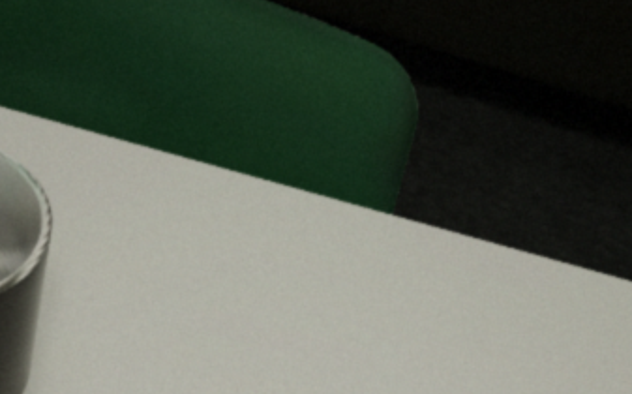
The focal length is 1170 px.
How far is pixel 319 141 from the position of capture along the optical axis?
0.74 metres

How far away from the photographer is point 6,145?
2.017 feet

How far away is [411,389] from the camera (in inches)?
22.28

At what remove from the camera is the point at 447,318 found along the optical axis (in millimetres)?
604

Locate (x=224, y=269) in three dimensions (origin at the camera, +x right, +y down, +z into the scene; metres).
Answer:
(-0.047, 0.037, 0.591)

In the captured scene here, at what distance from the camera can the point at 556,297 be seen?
63.3 cm

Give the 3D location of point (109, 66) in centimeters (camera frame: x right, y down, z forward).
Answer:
(-13.2, -8.3, 75.0)

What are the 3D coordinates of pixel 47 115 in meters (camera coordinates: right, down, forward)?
(-0.176, -0.054, 0.769)

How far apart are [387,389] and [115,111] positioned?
0.983 feet

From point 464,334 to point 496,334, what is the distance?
18 mm

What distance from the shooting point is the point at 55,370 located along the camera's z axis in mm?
525

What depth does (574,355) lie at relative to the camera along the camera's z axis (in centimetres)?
60.7

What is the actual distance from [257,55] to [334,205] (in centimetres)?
13.4

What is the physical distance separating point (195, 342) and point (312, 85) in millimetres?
225

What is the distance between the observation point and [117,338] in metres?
0.55

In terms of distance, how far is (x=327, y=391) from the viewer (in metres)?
0.55
